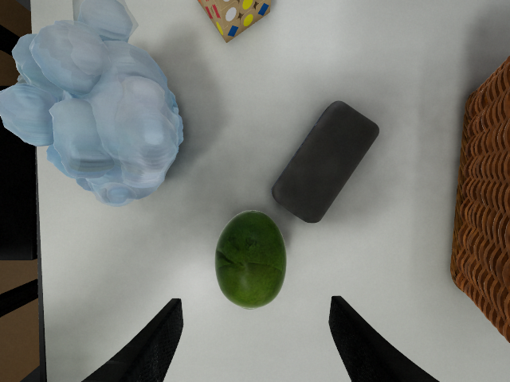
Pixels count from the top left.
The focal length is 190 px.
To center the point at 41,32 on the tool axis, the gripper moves 107 mm to the left and 154 mm up.
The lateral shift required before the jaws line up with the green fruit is 4 mm to the left.
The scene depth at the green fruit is 141 mm.
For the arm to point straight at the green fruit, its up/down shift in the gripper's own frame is 7 mm up.
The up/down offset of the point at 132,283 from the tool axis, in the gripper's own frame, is 47 mm down.
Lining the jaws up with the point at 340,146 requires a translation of 78 mm to the right and 99 mm up.
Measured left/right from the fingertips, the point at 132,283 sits 135 mm to the left.
